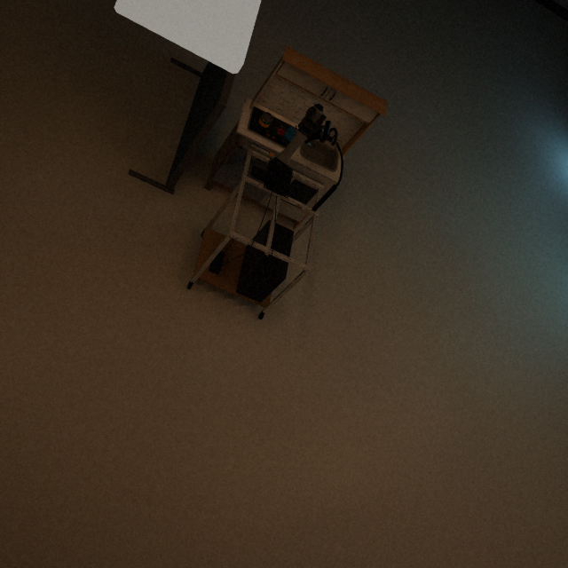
How far into the scene is the spot at pixel <464, 286>, counting from the camera?
The picture puts the spot at pixel <464, 286> at a depth of 5.22 m.

Of the spot at pixel <62, 378> and the spot at pixel <72, 162>, is the latter farther from the camera? Write 1 for yes and 0 for no.
1

What depth does the camera see the spot at pixel <122, 384> at?
The spot at pixel <122, 384> sits 3.65 m from the camera.

please estimate depth for the spot at pixel <89, 357>
The distance from the camera to the spot at pixel <89, 357> is 3.64 m.

What's the z-distance of the spot at pixel <319, 67> from the camera?
Along the camera's viewing axis, the spot at pixel <319, 67> is 3.99 m out.

Please compute the straight-line distance between the spot at pixel <464, 286> and the spot at pixel <62, 378>.
The spot at pixel <62, 378> lies at a distance from the spot at pixel <464, 286> of about 2.88 m.

